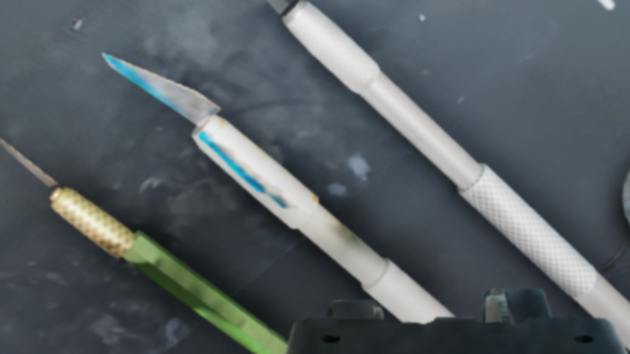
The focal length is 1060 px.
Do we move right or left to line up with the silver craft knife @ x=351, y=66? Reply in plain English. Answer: With the gripper as reference, the silver craft knife @ x=351, y=66 sits to the left.
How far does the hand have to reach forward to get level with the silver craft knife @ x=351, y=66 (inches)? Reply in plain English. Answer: In the pointing direction, the distance still to close between the jaws and the silver craft knife @ x=351, y=66 is 0.7 inches.
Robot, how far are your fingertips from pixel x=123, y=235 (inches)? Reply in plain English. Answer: The separation between the fingertips and pixel x=123, y=235 measures 2.7 inches.
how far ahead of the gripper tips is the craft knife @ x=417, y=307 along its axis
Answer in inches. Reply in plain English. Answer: The forward offset of the craft knife @ x=417, y=307 from the gripper's fingertips along the gripper's axis is 1.2 inches.
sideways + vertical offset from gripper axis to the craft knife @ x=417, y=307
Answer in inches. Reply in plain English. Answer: In the gripper frame, pointing the fingers straight at the craft knife @ x=417, y=307 calls for a shift of 0.1 inches to the left and 0.4 inches down.
